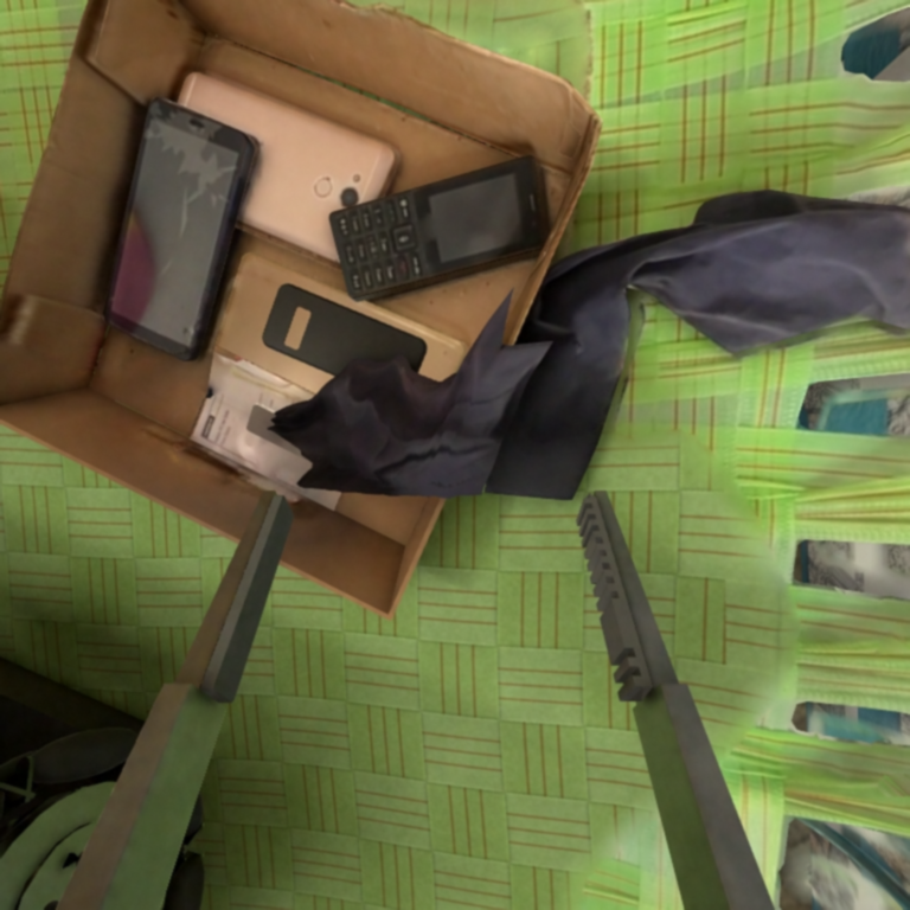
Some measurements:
What lateral correction lines the TCP up with the cream rounded rectangle at (247, 320) (meters)?
Approximately 0.142 meters left.
Is the black back cover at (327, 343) still farther away than 0.1 meters along the line the tool tip is pointing? Write 1 for yes and 0 for no.
1
Where along the depth axis is the dark smartphone at (159, 247), counting from the camera (meters)?
Roughly 0.295 meters.
Distance from the end of the fingers to the white printed paper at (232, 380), please. Answer in meters.
About 0.242 meters from the white printed paper.
how far do I still have to push forward to be even with the dark purple cloth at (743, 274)
Answer in meters.
0.137 meters forward.
